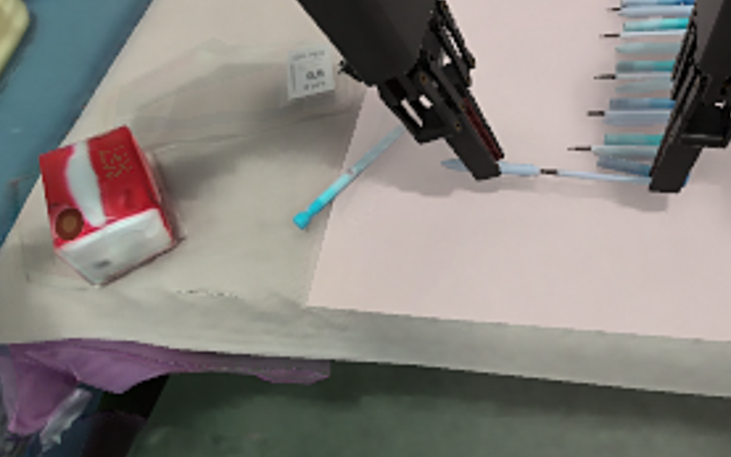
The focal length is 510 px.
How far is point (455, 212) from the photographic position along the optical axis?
455mm

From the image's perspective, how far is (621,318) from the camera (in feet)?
1.197

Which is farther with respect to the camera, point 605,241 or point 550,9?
point 550,9

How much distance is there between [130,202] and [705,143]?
443 mm

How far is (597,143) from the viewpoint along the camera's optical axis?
46.6 cm

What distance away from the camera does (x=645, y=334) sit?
354mm

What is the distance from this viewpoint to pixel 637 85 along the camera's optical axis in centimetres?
48.4

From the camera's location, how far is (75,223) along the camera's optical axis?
451 mm

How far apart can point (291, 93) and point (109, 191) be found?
194 mm

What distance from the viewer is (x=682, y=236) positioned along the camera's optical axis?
39.3cm

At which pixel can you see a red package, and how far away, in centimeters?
(98, 244), 45.0 centimeters

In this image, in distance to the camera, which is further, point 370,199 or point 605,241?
point 370,199

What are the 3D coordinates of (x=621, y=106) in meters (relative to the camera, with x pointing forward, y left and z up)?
(0.476, -0.244, 0.112)

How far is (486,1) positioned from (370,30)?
0.372 metres

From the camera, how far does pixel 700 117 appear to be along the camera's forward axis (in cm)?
32.2

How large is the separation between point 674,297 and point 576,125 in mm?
194

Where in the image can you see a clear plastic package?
[209,99]

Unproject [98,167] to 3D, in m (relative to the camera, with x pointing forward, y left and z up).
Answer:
(0.494, 0.234, 0.050)
